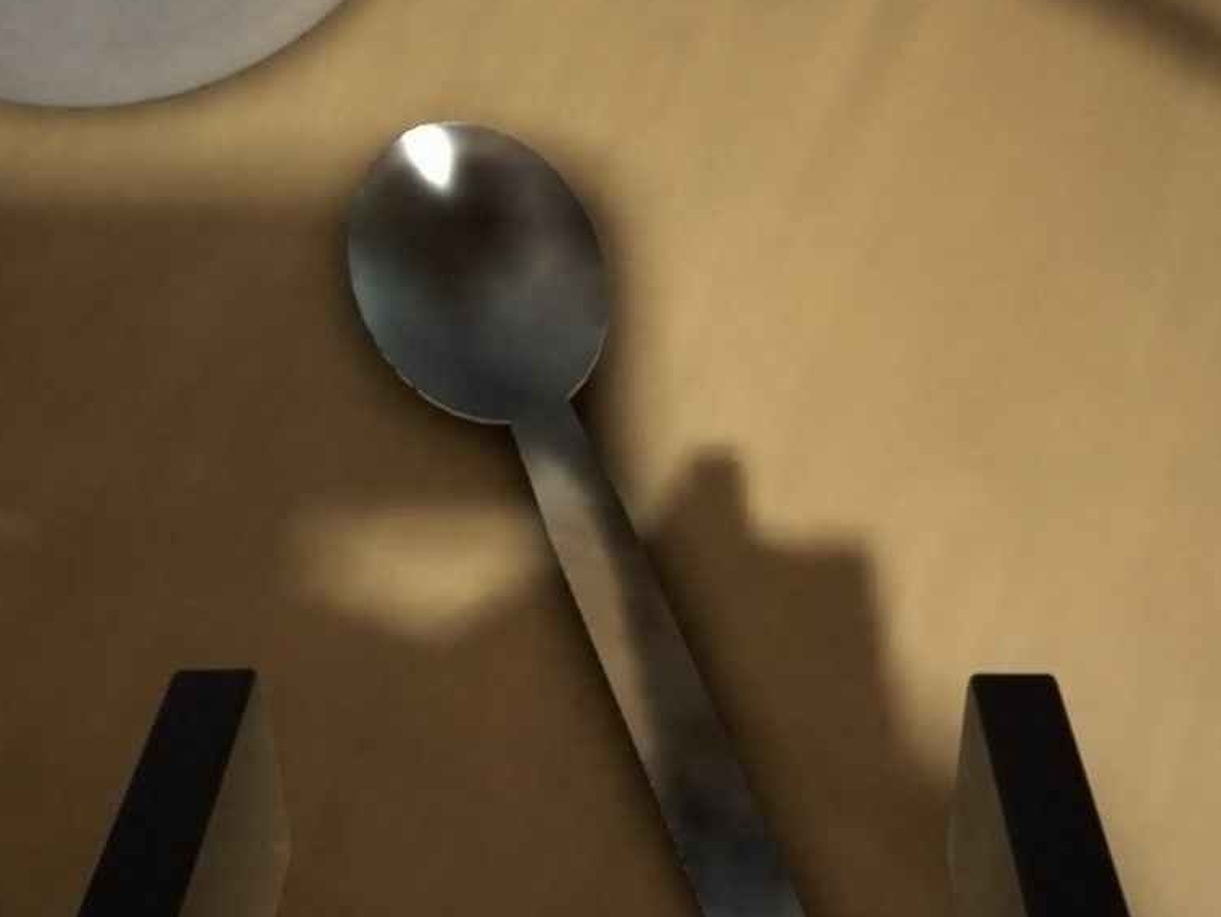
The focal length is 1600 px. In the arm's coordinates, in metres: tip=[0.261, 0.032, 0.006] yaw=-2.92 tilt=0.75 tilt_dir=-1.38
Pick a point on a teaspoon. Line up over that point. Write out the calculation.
Teaspoon: pixel (464, 327)
Going straight down, the gripper lands at: (618, 777)
Error right in the picture ≈ -0.022 m
Error up in the picture ≈ 0.064 m
Picture right, in the arm's axes = (cos(yaw), sin(yaw)) = (cos(-2.92), sin(-2.92)) = (-0.976, -0.220)
Picture up, in the arm's axes = (-sin(yaw), cos(yaw)) = (0.220, -0.976)
Move = error right * picture right + error up * picture up = -0.022 * (-0.976, -0.220) + 0.064 * (0.220, -0.976) = (0.036, -0.058) m
New position = tip + move = (0.261, 0.032) + (0.036, -0.058) = (0.297, -0.026) m
Distance to move = sqrt(0.036^2 + (-0.058)^2) = 0.068 m
Lined up before the move (within 0.02 m)? 0.068 >= 0.02, so no
